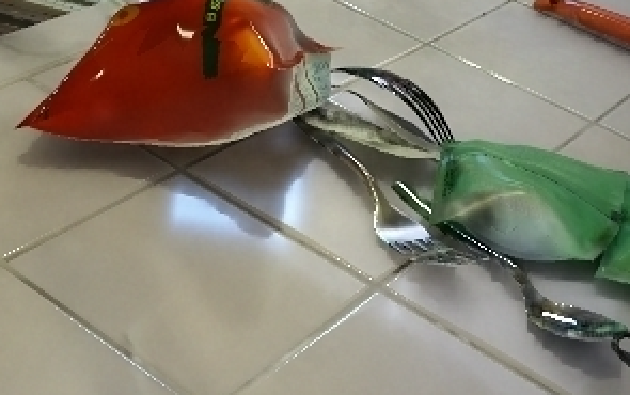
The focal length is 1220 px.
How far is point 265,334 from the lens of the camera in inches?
18.93

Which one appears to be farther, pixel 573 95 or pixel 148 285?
pixel 573 95

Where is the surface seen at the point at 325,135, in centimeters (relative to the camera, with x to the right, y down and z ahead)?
(0.5, -3.1, 60.0)

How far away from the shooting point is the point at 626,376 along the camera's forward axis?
1.651 feet

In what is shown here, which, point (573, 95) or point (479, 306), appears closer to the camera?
point (479, 306)

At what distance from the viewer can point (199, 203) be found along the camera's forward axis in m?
0.546

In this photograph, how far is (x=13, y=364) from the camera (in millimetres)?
439

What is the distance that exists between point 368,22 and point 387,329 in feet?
0.954

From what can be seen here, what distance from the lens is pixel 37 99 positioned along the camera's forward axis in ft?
1.948

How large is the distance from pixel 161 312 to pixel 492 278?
0.153 metres

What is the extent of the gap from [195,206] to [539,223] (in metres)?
0.153

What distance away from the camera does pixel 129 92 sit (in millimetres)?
534

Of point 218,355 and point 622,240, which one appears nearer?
point 218,355

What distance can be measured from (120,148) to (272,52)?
0.110 metres

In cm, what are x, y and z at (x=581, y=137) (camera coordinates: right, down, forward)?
(14.5, -3.3, 66.8)

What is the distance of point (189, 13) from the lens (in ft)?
1.731

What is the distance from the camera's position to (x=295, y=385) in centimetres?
46.0

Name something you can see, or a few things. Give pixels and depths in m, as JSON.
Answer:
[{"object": "spatula", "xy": [611, 20], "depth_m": 0.776}, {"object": "red snack bag", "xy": [189, 39], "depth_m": 0.525}, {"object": "metal fork", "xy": [389, 223], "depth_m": 0.555}, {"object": "silver spoon", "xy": [556, 312], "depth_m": 0.526}]
